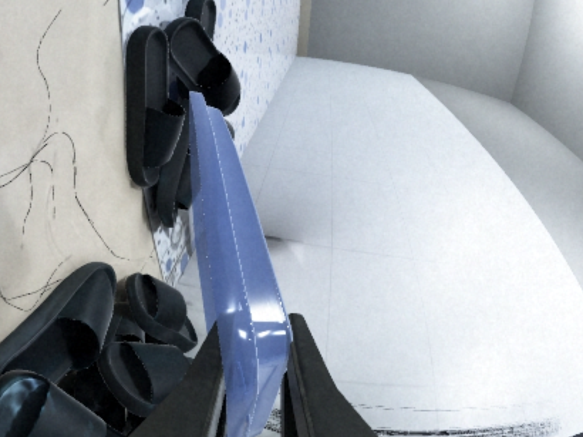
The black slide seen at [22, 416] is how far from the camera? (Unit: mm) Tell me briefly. Roughly 174mm.
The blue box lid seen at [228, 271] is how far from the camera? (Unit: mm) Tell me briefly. Roughly 80mm.
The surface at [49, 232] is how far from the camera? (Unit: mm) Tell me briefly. Roughly 278mm.
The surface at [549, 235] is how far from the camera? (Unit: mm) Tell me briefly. Roughly 1076mm.
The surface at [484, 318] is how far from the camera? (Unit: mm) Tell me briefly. Roughly 738mm.
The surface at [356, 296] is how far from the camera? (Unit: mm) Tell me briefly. Roughly 773mm.
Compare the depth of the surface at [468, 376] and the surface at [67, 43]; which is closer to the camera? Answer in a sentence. I'd say the surface at [67, 43].
